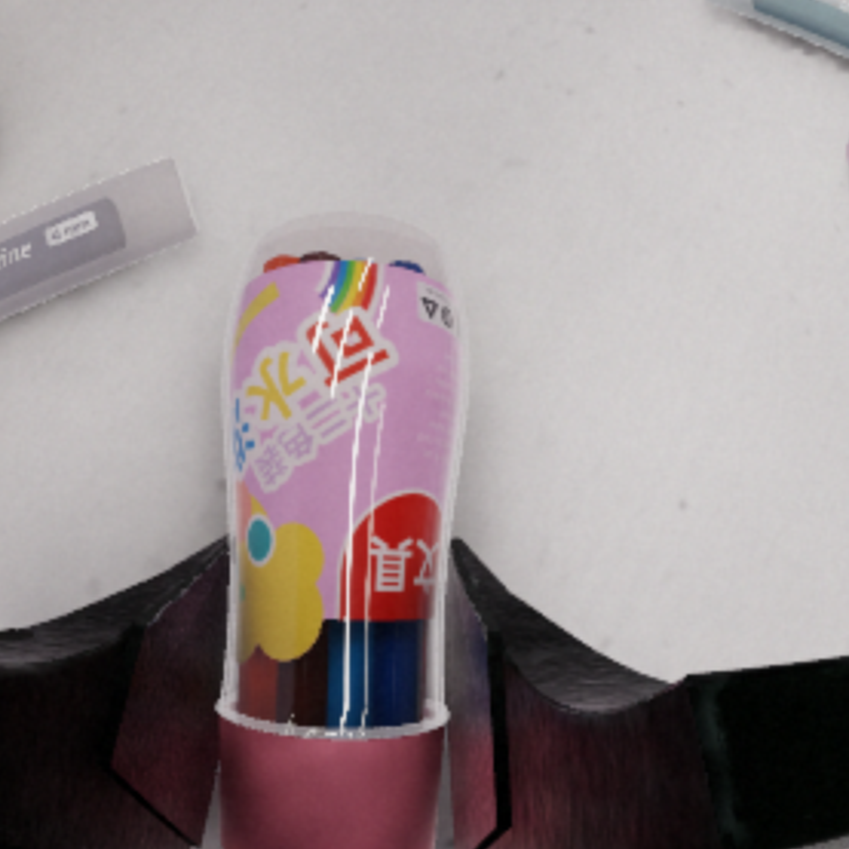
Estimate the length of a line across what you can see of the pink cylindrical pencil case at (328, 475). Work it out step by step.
True size ≈ 4.1 cm
Edges: (227, 474), (456, 478)
Apparent size = sqrt((456 - 227)^2 + (478 - 474)^2) = 229 px
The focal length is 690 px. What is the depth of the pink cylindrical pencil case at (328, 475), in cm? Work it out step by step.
Depth = focal length * true size / apparent size = 690 * 4.1 / 229 = 12.4 cm
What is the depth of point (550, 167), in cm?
17.9
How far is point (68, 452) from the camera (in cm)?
16.4
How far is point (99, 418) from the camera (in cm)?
16.6
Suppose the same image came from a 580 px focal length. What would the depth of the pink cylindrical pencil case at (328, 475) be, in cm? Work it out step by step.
Depth = focal length * true size / apparent size = 580 * 4.1 / 229 = 10.4 cm
